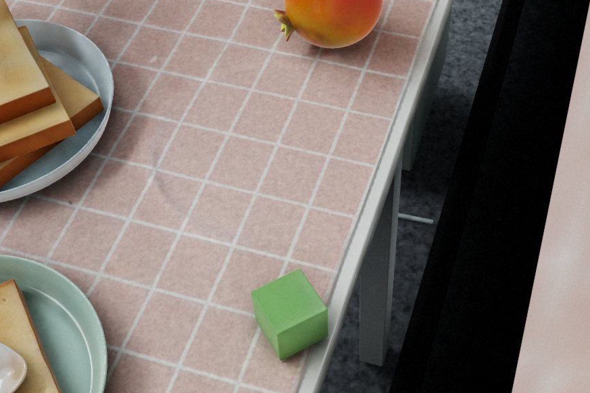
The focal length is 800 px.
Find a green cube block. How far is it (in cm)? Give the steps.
Position in the image: (295, 327)
Endpoints: (273, 280), (308, 346)
Span in the image = √((308 − 273)² + (346 − 280)²) = 75 px
Real span ≈ 4.6 cm
Depth = focal length × real span ÷ span in the image = 800 × 4.6 ÷ 75 = 49.1 cm
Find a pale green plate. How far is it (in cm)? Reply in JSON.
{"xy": [64, 327], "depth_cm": 50.0}
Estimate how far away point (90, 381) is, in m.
0.479
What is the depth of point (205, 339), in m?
0.497
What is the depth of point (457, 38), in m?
1.729
